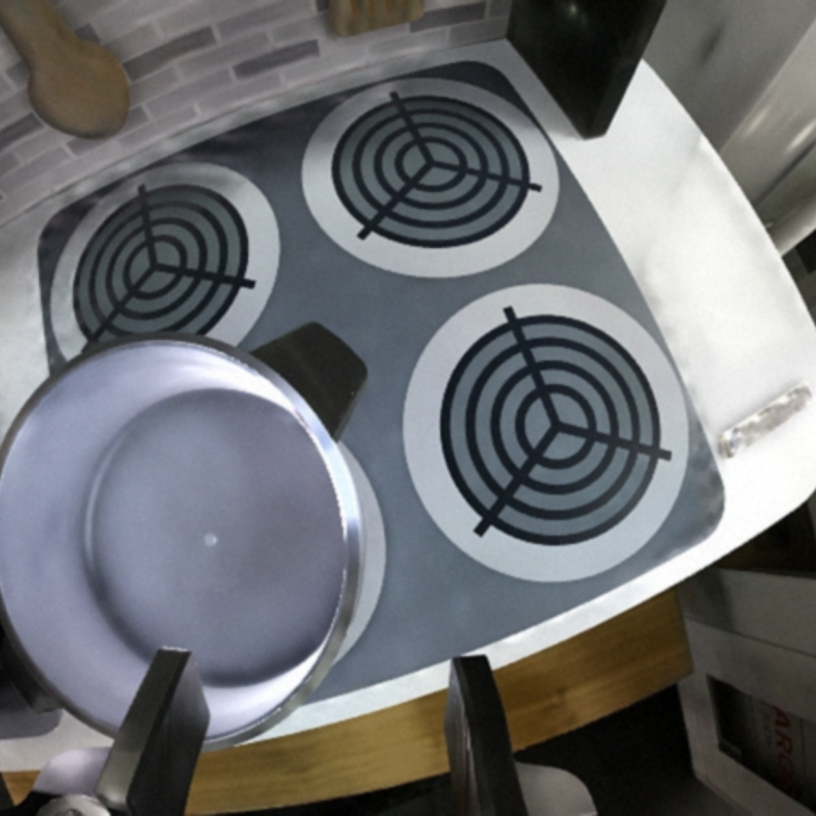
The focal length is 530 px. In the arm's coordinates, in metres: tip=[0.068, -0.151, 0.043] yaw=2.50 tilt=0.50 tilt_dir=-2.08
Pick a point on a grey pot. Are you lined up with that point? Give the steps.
Grey pot: pixel (164, 468)
Going straight down, the gripper lands at: (361, 607)
Offset right in the image ≈ -0.078 m
Offset up in the image ≈ 0.051 m
Image right, in the arm's axes = (cos(yaw), sin(yaw)) = (cos(2.50), sin(2.50)) = (-0.801, 0.598)
Image up, in the arm's axes = (-sin(yaw), cos(yaw)) = (-0.598, -0.801)
Move = offset right × image right + offset up × image up = -0.078 × (-0.801, 0.598) + 0.051 × (-0.598, -0.801) = (0.032, -0.087) m
Goal = tip + move = (0.068, -0.151) + (0.032, -0.087) = (0.100, -0.238) m
Distance to move = √(0.032² + (-0.087)²) = 0.093 m
Lined up (within 0.02 m)? 0.093 ≥ 0.02, so no
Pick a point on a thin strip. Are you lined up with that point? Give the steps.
Thin strip: pixel (748, 427)
Going straight down, the gripper lands at: (361, 607)
Offset right in the image ≈ 0.162 m
Offset up in the image ≈ 0.062 m
Image right, in the arm's axes = (cos(yaw), sin(yaw)) = (cos(2.50), sin(2.50)) = (-0.801, 0.598)
Image up, in the arm's axes = (-sin(yaw), cos(yaw)) = (-0.598, -0.801)
Move = offset right × image right + offset up × image up = 0.162 × (-0.801, 0.598) + 0.062 × (-0.598, -0.801) = (-0.167, 0.047) m
Goal = tip + move = (0.068, -0.151) + (-0.167, 0.047) = (-0.099, -0.104) m
Distance to move = √((-0.167)² + 0.047²) = 0.173 m
Lined up (within 0.02 m)? 0.173 ≥ 0.02, so no
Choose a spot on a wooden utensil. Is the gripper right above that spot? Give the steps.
Wooden utensil: pixel (97, 90)
Going straight down, the gripper lands at: (361, 607)
Offset right in the image ≈ -0.112 m
Offset up in the image ≈ 0.205 m
Image right, in the arm's axes = (cos(yaw), sin(yaw)) = (cos(2.50), sin(2.50)) = (-0.801, 0.598)
Image up, in the arm's axes = (-sin(yaw), cos(yaw)) = (-0.598, -0.801)
Move = offset right × image right + offset up × image up = -0.112 × (-0.801, 0.598) + 0.205 × (-0.598, -0.801) = (-0.033, -0.231) m
Goal = tip + move = (0.068, -0.151) + (-0.033, -0.231) = (0.035, -0.382) m
Distance to move = √((-0.033)² + (-0.231)²) = 0.233 m
Lined up (within 0.02 m)? 0.233 ≥ 0.02, so no
